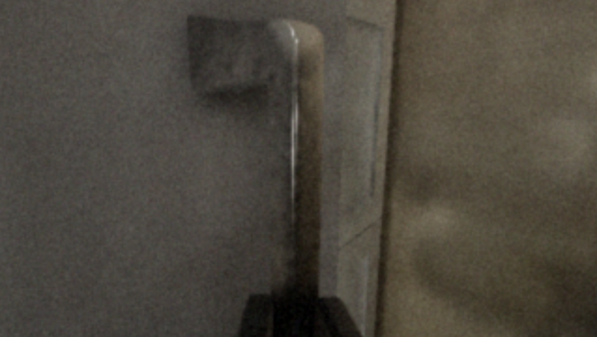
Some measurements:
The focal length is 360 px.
**Question:** Which one is closer up, the point at (532, 83) or the point at (251, 124)?
Options: the point at (532, 83) | the point at (251, 124)
**Answer:** the point at (251, 124)

**Question:** How far away does the point at (122, 47) sit from the point where this was shot?
Options: 15 centimetres | 8 centimetres
**Answer:** 8 centimetres

**Question:** I'm wondering how far the point at (532, 83) is from the point at (122, 47).
Options: 21 centimetres | 81 centimetres | 11 centimetres | 41 centimetres
**Answer:** 81 centimetres

**Question:** what is distance of the point at (517, 311) to the camera
Options: 41 centimetres | 80 centimetres | 158 centimetres
**Answer:** 80 centimetres

**Question:** Straight-line distance, the point at (515, 195) to the point at (231, 0)?
Options: 19 centimetres | 9 centimetres | 40 centimetres | 81 centimetres
**Answer:** 81 centimetres

**Question:** How much distance separates the camera from the point at (515, 195)?
Options: 356 centimetres | 76 centimetres | 128 centimetres | 213 centimetres
**Answer:** 76 centimetres

**Question:** How much distance lies between the point at (517, 311) and the point at (390, 234), point to point?
Options: 19 centimetres | 31 centimetres
**Answer:** 31 centimetres

